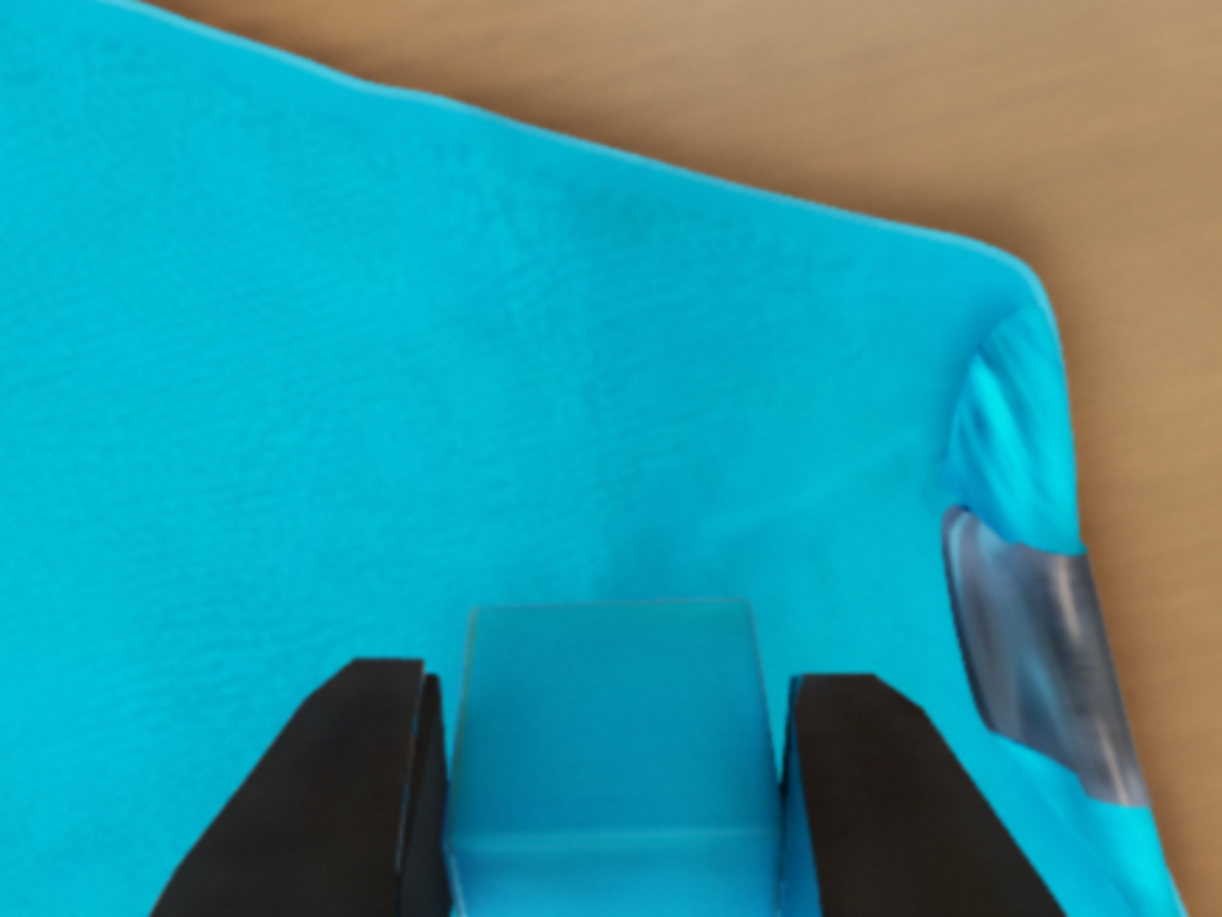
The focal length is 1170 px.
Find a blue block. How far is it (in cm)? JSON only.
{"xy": [672, 915], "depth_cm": 10.8}
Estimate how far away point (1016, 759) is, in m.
0.173
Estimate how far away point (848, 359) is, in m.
0.168
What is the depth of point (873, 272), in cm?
16.5
